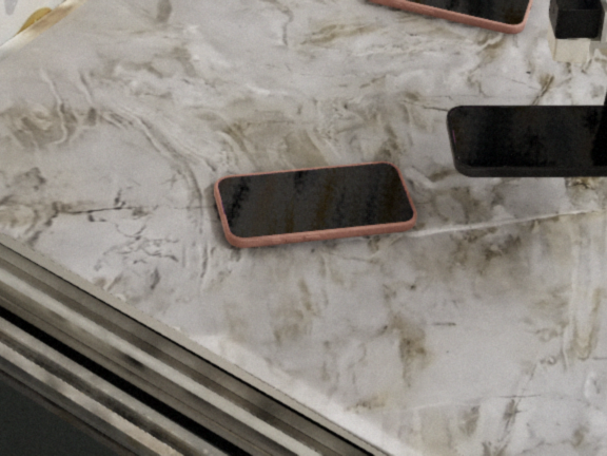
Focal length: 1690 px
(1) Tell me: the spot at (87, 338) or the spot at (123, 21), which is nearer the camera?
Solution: Should be the spot at (87, 338).
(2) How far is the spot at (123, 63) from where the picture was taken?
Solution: It's roughly 1.44 m from the lens.
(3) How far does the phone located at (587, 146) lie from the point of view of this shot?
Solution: About 1.26 m.
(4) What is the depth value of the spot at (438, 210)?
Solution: It's roughly 1.33 m from the lens.
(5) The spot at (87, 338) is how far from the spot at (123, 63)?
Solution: approx 0.30 m
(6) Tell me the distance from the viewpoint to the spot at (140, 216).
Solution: Roughly 1.31 m from the viewpoint.
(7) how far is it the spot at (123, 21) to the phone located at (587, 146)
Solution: That's roughly 0.45 m.
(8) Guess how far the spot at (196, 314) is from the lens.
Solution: The depth is 1.24 m.
